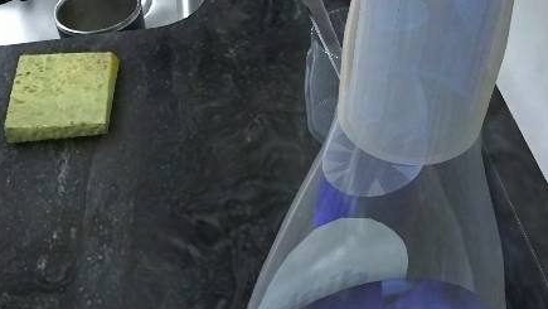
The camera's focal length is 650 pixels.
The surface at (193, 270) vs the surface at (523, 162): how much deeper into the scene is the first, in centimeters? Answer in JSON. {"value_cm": 8.2}
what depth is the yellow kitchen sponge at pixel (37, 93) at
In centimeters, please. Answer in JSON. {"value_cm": 46.7}
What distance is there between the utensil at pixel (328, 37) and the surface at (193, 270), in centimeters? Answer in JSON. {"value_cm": 15.5}
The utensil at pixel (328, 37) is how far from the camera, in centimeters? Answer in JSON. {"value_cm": 37.5}
